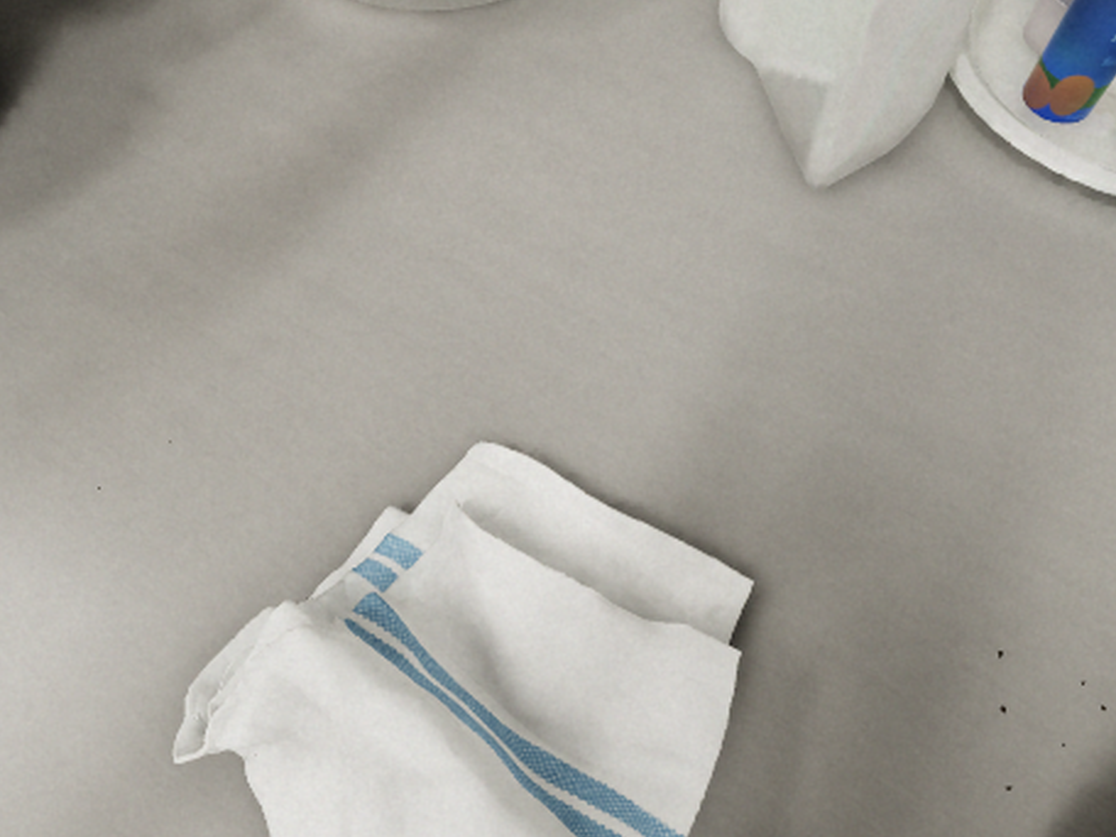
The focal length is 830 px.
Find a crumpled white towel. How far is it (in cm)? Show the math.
Pixel: (451, 708)
Endpoints: (272, 607), (687, 834)
Size in pixels = √((687 - 272)² + (834 - 607)²) = 473 px
Physical size ≈ 15.2 cm
Distance from the camera = focal length · physical size / size in pixels = 830 · 15.2 / 473 = 26.7 cm
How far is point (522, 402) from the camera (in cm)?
39.1
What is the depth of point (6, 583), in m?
0.35
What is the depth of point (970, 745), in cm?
31.8
